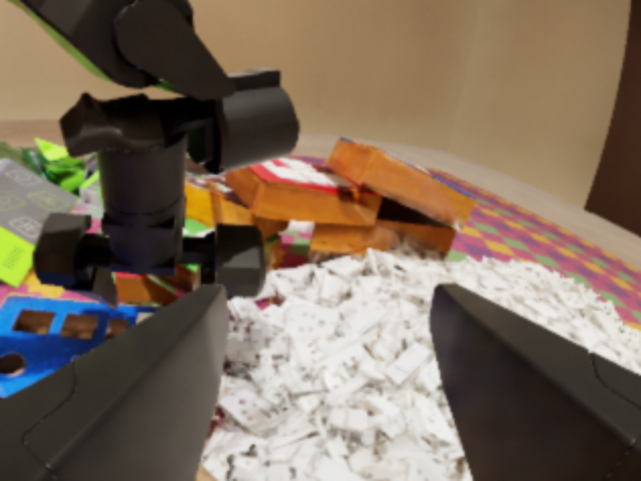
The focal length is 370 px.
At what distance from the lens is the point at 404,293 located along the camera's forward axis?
1.532 ft

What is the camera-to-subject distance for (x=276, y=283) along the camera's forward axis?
1.664ft

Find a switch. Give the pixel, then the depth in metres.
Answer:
[366,317], 0.400 metres

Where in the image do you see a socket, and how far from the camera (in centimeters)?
[325, 323], 40.0 centimeters

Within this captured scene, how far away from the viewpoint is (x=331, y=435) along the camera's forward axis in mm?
294

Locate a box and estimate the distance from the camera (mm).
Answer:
(386, 173), 472 mm

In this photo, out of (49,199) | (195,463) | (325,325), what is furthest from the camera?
(49,199)

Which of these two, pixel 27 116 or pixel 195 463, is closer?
pixel 195 463

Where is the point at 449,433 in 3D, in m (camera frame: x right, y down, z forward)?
(0.119, 0.179, 0.297)

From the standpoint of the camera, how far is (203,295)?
63 mm

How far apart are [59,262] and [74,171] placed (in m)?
0.530

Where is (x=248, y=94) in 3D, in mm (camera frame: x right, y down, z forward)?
(-46, -93, 220)

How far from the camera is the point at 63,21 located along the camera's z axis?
11.7cm

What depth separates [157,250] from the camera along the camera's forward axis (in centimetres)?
23.3

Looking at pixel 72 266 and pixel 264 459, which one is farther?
pixel 264 459

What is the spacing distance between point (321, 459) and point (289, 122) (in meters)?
0.259

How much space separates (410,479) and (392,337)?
0.154 metres

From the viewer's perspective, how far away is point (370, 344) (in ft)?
1.243

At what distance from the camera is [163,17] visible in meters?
0.141

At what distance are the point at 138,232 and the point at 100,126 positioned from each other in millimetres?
77
